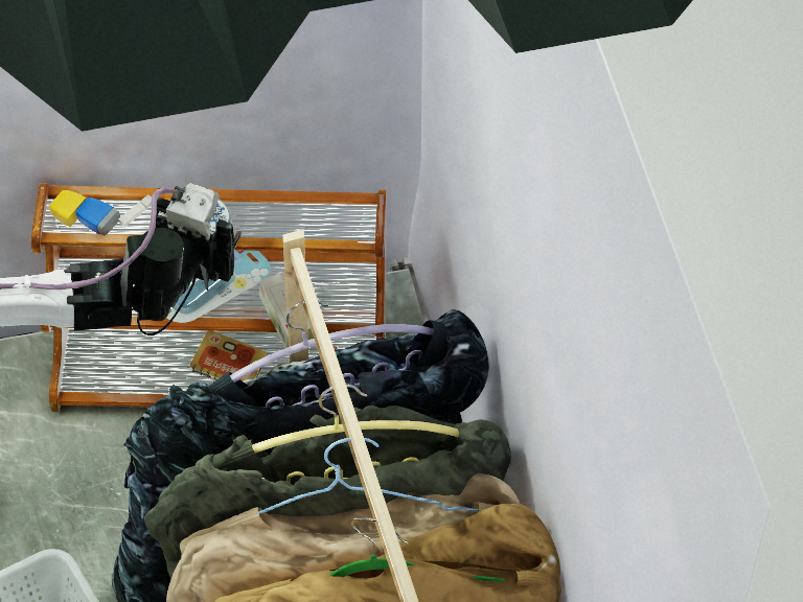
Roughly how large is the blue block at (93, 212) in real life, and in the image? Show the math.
True span ≈ 5.4 cm
Edge pixels: (81, 204), (113, 226)
Span in the image = √((113 − 81)² + (226 − 204)²) = 39 px
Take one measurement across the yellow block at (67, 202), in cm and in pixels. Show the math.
True span ≈ 4.6 cm
Edge pixels: (58, 221), (73, 192)
Span in the image = √((73 − 58)² + (221 − 192)²) = 33 px
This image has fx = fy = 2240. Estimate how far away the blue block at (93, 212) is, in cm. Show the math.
Distance = focal length × true span ÷ span in the image = 2240 × 5.4 ÷ 39 = 310.2 cm
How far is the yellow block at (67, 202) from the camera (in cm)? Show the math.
Distance = focal length × true span ÷ span in the image = 2240 × 4.6 ÷ 33 = 312.2 cm
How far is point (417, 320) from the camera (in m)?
3.371
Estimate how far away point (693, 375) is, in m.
1.898
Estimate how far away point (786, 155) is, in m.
4.567
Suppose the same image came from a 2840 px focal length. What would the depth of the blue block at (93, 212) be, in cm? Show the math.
Distance = focal length × true span ÷ span in the image = 2840 × 5.4 ÷ 39 = 393.2 cm
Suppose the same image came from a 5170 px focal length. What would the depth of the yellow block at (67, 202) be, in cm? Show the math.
Distance = focal length × true span ÷ span in the image = 5170 × 4.6 ÷ 33 = 720.7 cm
